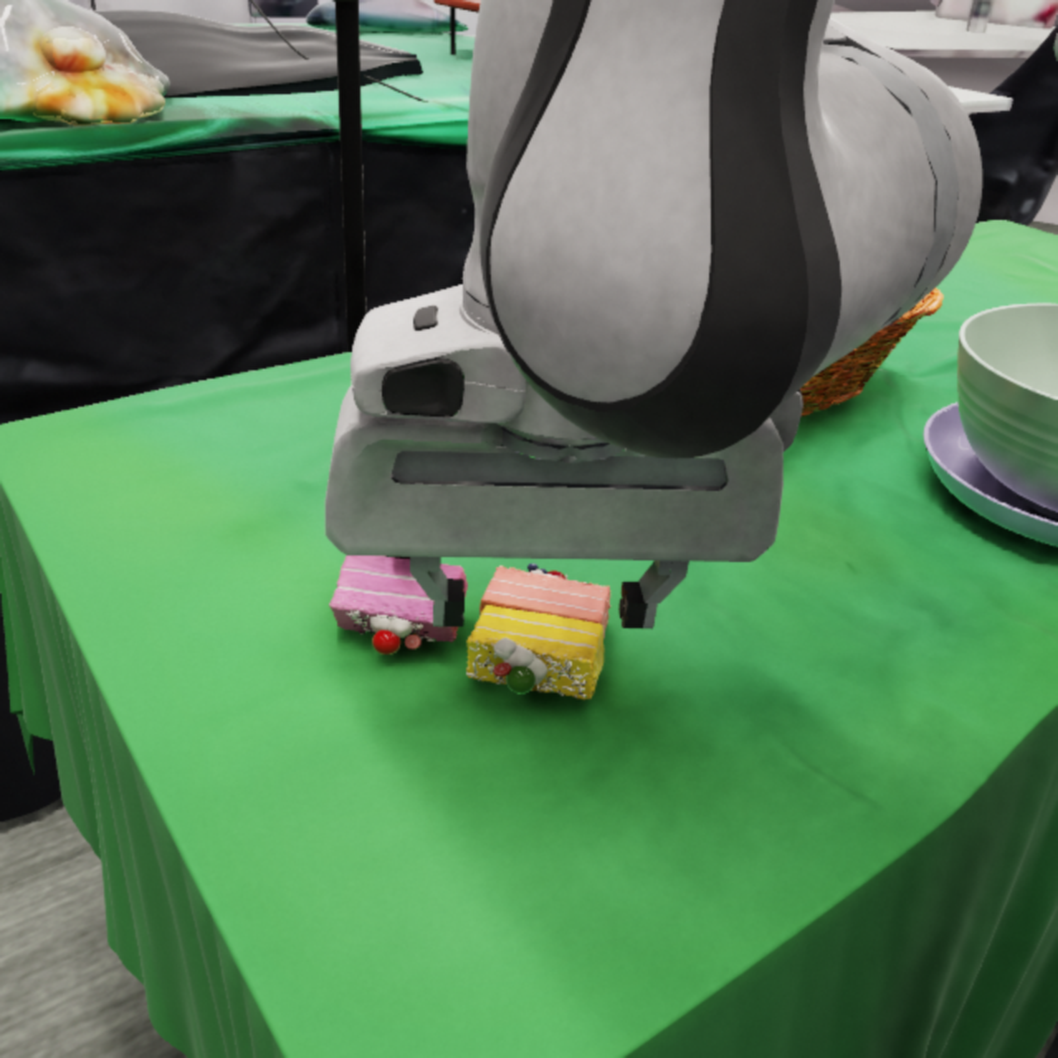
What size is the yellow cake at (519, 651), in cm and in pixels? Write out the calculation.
Real size ≈ 6.9 cm
Edge pixels: (467, 644), (603, 664)
Size in the image = √((603 - 467)² + (664 - 644)²) = 137 px
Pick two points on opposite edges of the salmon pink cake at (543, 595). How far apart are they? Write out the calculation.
Real size ≈ 6.5 cm
Edge pixels: (487, 585), (609, 608)
Size in the image = √((609 - 487)² + (608 - 585)²) = 124 px
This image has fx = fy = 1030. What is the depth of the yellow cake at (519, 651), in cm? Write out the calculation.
Depth = focal length · real size / size in the image = 1030 · 6.9 / 137 = 51.9 cm
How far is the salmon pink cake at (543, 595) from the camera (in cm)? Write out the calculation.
Depth = focal length · real size / size in the image = 1030 · 6.5 / 124 = 54.0 cm
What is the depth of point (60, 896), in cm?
121.7
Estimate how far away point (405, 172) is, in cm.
121.6
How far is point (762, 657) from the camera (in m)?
0.543
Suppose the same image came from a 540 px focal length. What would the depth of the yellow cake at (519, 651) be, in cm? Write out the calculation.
Depth = focal length · real size / size in the image = 540 · 6.9 / 137 = 27.2 cm
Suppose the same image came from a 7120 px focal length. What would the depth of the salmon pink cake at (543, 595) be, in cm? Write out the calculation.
Depth = focal length · real size / size in the image = 7120 · 6.5 / 124 = 373.2 cm
